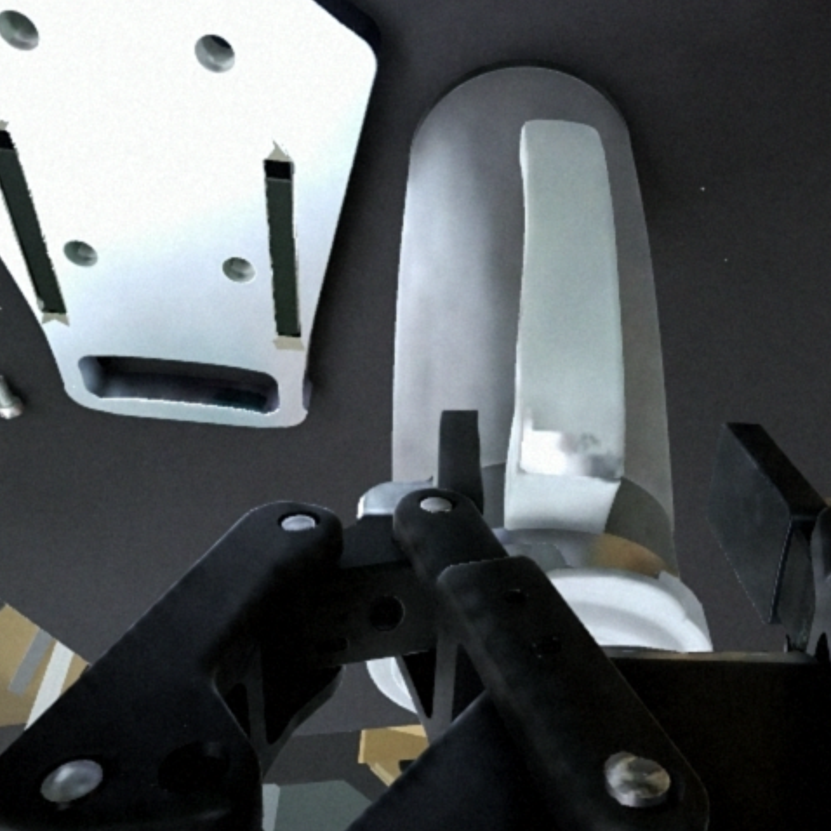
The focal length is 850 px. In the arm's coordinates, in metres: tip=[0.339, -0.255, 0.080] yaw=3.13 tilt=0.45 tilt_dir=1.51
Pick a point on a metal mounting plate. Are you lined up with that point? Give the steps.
Metal mounting plate: at (70, 155)
Going straight down, the gripper lands at: (580, 366)
Offset right in the picture ≈ -0.187 m
Offset up in the picture ≈ -0.063 m (measured in the arm's xy plane; from this camera angle, the point appears above the landing spot)
Picture right, in the arm's axes = (cos(yaw), sin(yaw)) = (cos(3.13), sin(3.13)) = (-1.000, 0.012)
Picture up, in the arm's axes = (-sin(yaw), cos(yaw)) = (-0.012, -1.000)
Move = offset right * picture right + offset up * picture up = -0.187 * (-1.000, 0.012) + (-0.063) * (-0.012, -1.000) = (0.188, 0.061) m
New position = tip + move = (0.339, -0.255) + (0.188, 0.061) = (0.527, -0.194) m
Distance to move = sqrt(0.188^2 + 0.061^2) = 0.198 m
Lined up (within 0.02 m)? 0.198 >= 0.02, so no
